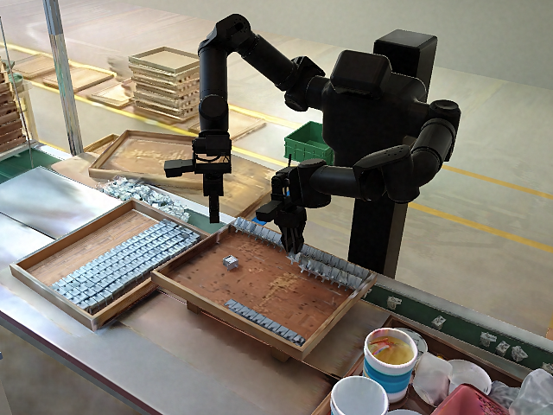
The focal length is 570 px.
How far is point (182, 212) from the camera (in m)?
2.076
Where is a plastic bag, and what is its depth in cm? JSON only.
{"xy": [438, 378], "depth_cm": 136.3}
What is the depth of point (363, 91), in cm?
151.9
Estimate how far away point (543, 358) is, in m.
1.554
